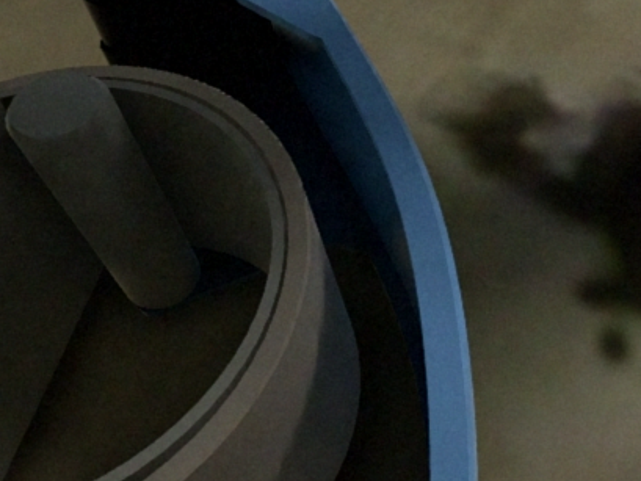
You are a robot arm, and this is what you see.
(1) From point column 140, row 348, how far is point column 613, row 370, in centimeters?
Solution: roughly 9.9 cm
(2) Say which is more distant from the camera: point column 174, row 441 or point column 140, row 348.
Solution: point column 140, row 348
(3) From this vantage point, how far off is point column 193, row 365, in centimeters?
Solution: roughly 15.5 cm
